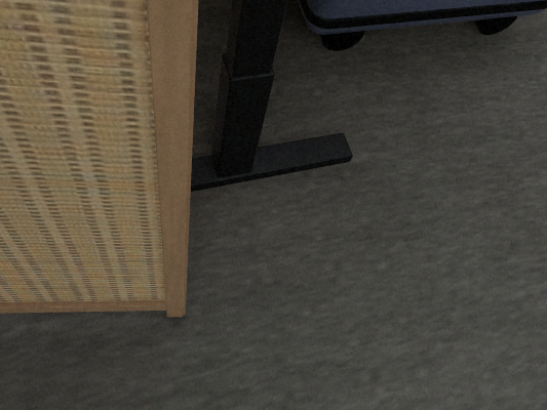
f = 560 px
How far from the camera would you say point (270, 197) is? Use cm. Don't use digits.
one hundred twenty-seven centimetres
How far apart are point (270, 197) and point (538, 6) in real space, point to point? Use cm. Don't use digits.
ninety-one centimetres
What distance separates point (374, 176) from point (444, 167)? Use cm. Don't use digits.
nineteen centimetres
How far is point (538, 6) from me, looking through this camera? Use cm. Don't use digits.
one hundred forty-nine centimetres
